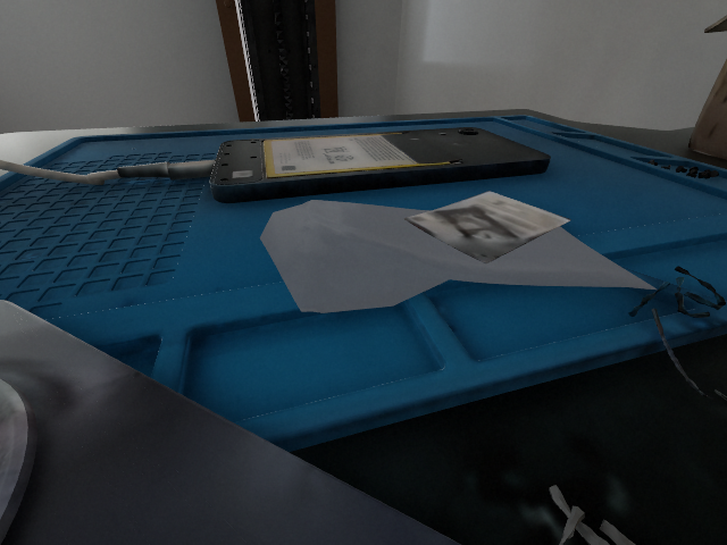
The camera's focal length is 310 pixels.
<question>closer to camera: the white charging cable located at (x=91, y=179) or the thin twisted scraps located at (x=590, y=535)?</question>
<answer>thin twisted scraps</answer>
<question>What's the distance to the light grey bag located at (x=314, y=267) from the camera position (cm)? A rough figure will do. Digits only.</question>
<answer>8</answer>
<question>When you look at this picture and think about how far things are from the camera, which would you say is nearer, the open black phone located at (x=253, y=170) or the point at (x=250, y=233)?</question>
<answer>point at (x=250, y=233)</answer>
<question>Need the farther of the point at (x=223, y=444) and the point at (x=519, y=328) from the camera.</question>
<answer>point at (x=519, y=328)</answer>
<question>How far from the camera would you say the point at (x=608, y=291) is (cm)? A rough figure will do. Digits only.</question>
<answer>9</answer>
